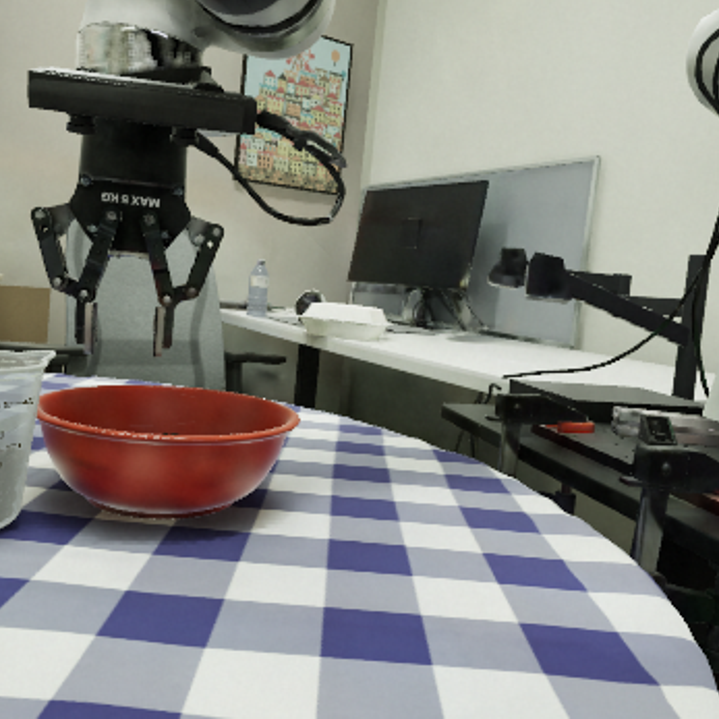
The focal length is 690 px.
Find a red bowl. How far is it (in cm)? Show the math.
Location: (90, 440)
Edge pixels: (47, 452), (279, 452)
Size in pixels = 279 − 47 = 232 px
Actual size ≈ 12.8 cm
Depth = focal length × actual size ÷ size in pixels = 690 × 12.8 ÷ 232 = 38.1 cm
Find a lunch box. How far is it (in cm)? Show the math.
Location: (357, 318)
Edge pixels: (294, 316), (387, 325)
Size in pixels = √((387 − 294)² + (325 − 316)²) = 93 px
Actual size ≈ 22.8 cm
Depth = focal length × actual size ÷ size in pixels = 690 × 22.8 ÷ 93 = 169.2 cm
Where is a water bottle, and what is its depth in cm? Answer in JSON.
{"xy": [255, 282], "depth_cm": 210.4}
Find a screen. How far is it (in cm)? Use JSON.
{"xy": [413, 241], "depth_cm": 233.7}
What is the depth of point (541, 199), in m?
2.107
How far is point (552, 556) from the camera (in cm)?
39.2
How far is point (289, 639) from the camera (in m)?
0.274
